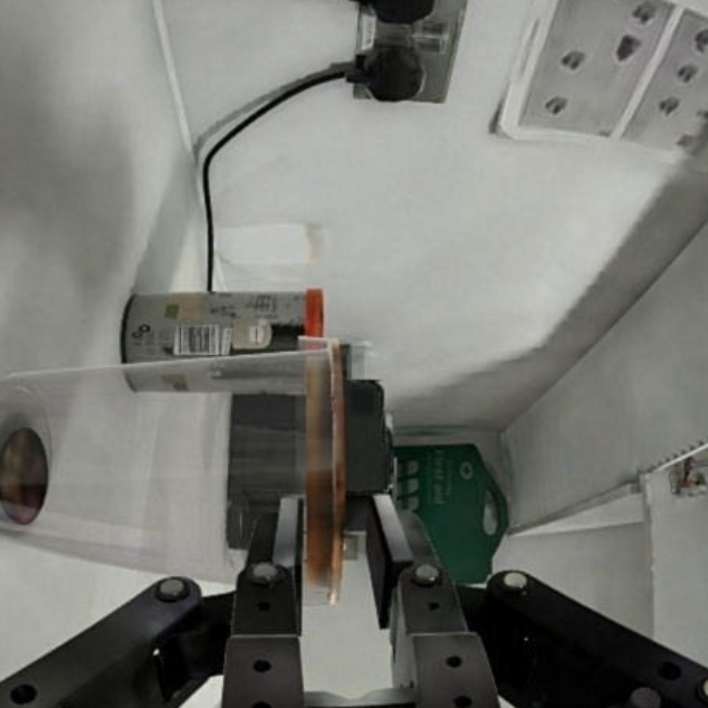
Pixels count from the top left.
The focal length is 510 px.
The distance between the camera and the clear plastic tub at <92, 453> comes out to 14.7 cm.
From where the picture was taken, the paper sheet at <645, 85> is about 40.3 cm away.
From the lens, the spot at pixel <510, 211> is about 58.4 cm away.
Taking the spot at pixel <174, 327> as the reference, the spot at pixel <380, 443> is farther away by 45.6 cm.
Of the spot at pixel <295, 556> and the spot at pixel <583, 505>, the one farther from the camera is the spot at pixel <583, 505>.
Of the spot at pixel <3, 228> and the spot at pixel <315, 247>, the lower depth value goes to the spot at pixel <3, 228>.
The direct distance between the paper sheet at <645, 85> and the clear plastic tub at <92, 453> works out to 53.8 cm.
